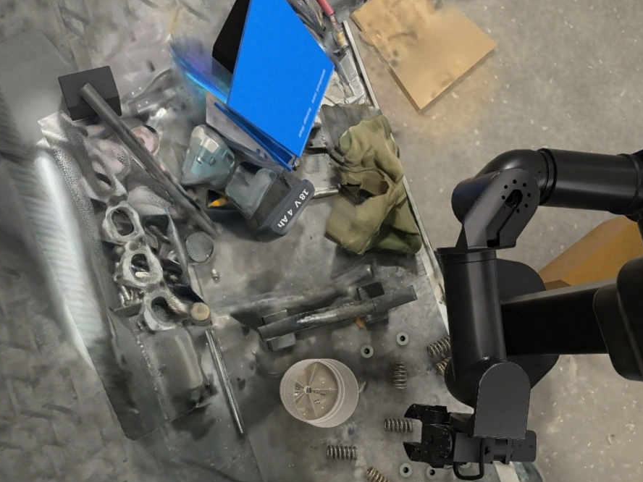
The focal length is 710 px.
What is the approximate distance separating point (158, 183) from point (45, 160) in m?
0.197

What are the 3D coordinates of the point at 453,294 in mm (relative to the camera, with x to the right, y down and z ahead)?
(182, 74, 977)

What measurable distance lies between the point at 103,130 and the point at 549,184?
78.4cm

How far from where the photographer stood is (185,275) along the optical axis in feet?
4.228

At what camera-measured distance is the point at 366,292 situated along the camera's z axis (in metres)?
1.370

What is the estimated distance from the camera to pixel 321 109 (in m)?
1.428

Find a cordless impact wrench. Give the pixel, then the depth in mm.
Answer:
[215, 167], 1295 mm

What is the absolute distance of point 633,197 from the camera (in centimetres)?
104.0

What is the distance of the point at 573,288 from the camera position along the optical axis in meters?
1.752

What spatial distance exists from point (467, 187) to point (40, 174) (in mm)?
745

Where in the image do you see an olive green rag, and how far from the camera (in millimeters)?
(366,159), 1348 millimeters

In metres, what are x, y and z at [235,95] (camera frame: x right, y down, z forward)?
(-0.149, -0.253, 1.235)

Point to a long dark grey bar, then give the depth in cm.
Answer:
(374, 299), 126.5 cm

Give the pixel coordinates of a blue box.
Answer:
(279,62)

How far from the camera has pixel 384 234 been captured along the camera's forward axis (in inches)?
54.33

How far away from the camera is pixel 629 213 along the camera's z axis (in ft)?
3.494

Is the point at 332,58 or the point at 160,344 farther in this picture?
the point at 332,58

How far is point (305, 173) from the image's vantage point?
4.598 ft

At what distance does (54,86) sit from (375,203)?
2.038ft

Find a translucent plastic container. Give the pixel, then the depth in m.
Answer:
[314, 377], 1.333 m

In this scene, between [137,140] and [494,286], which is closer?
[494,286]

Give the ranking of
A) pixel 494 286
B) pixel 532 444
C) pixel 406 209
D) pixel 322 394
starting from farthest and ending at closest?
pixel 406 209, pixel 322 394, pixel 532 444, pixel 494 286
